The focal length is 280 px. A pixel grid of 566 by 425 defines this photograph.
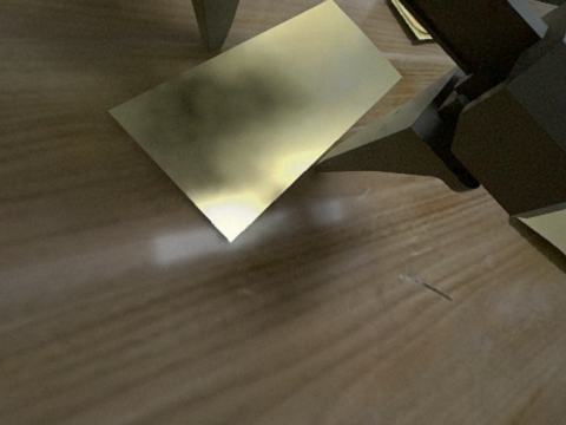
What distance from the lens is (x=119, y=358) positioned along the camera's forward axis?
0.093 meters

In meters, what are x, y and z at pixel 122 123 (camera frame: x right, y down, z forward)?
(-0.073, -0.040, 0.118)

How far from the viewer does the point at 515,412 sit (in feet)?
0.561

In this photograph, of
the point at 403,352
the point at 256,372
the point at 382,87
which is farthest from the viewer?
the point at 382,87

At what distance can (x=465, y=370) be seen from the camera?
0.540 ft

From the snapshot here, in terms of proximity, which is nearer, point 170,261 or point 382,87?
point 170,261

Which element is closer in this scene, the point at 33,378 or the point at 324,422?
the point at 33,378

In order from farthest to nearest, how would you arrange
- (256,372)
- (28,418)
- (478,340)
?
(478,340) → (256,372) → (28,418)

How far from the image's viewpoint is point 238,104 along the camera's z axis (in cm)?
15.1

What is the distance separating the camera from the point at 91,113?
0.378 feet

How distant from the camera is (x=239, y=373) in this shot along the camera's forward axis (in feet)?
0.364

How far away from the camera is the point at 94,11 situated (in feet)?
0.432

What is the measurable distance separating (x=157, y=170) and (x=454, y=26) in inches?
4.60

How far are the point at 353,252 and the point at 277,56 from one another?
0.414 feet

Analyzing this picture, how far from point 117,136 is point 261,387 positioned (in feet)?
0.402

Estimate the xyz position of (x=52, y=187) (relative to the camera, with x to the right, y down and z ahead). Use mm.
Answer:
(-91, -10, 99)

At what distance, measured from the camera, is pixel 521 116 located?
7.5 centimetres

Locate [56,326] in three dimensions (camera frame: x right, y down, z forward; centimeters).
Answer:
(-7.8, 3.9, 8.7)

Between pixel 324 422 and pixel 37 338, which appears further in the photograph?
pixel 324 422

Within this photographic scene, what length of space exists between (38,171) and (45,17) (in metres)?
0.080

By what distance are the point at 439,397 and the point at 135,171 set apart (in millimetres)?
180

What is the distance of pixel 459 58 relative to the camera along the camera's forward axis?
0.319 ft
